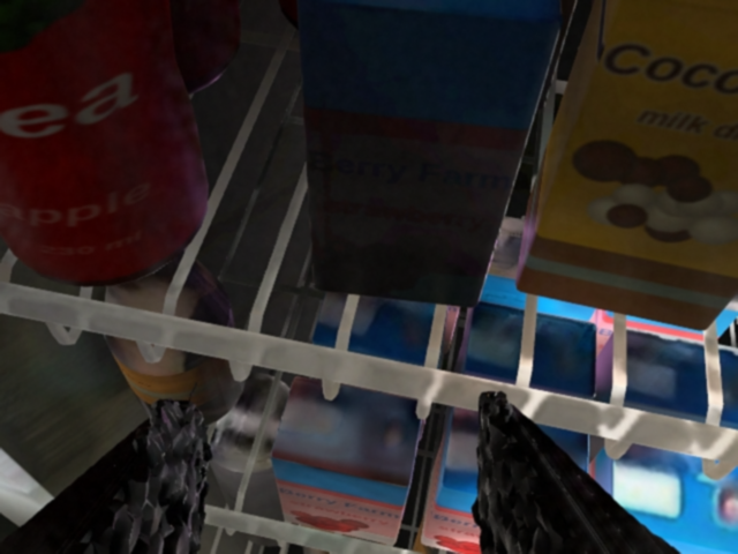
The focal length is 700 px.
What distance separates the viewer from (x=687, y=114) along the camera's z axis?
118 millimetres

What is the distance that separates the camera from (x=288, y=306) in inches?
23.57

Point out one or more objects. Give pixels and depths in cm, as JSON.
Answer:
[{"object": "white wire shelf", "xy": [250, 521], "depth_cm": 27.5}, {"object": "blue topped carton", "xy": [363, 444], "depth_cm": 22.9}]

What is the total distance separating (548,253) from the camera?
156 mm

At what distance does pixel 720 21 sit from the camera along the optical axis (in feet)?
0.342

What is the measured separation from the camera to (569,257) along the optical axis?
6.11 inches

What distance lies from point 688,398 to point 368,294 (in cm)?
13.9

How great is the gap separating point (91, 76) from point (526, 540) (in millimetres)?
99

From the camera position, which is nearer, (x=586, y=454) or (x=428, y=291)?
(x=428, y=291)

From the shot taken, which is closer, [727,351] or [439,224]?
[439,224]

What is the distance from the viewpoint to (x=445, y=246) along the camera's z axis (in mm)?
148

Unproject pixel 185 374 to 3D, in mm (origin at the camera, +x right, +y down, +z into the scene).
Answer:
(-69, 36, 262)

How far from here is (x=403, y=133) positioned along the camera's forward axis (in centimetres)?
12.3

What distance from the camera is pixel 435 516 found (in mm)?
247

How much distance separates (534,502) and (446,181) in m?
0.074

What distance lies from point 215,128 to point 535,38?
0.854 feet

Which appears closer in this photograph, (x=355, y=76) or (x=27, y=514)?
(x=355, y=76)

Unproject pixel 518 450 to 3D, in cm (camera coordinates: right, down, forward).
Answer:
(1.7, 2.0, 8.1)
